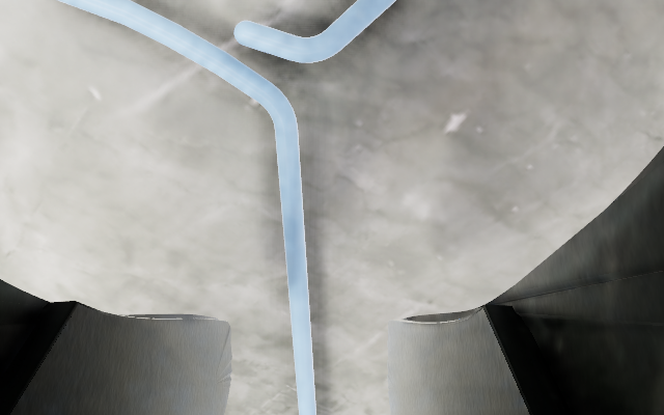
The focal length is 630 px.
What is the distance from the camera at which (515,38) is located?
11.2 centimetres

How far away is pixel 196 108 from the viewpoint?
119 millimetres

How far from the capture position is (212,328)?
0.325 ft

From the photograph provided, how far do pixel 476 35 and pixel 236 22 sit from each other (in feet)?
0.141

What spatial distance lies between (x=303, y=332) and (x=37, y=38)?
77mm

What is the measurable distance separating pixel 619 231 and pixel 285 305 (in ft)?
0.383

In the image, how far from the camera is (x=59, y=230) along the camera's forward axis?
0.132 meters

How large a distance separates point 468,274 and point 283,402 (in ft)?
0.192

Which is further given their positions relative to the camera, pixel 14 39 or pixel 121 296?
pixel 121 296

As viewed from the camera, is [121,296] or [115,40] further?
[121,296]

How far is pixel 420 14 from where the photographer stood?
110 mm

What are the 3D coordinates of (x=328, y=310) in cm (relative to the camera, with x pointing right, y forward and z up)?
(-0.1, 14.4, -2.4)

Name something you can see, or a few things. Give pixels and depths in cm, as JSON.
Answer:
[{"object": "blue hanger", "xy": [302, 356], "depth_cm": 13.7}]

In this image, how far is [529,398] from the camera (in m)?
0.040

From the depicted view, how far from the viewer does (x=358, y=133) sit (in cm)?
12.1

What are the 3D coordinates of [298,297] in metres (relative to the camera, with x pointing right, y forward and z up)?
(-0.007, 0.129, -0.018)

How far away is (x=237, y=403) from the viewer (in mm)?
159
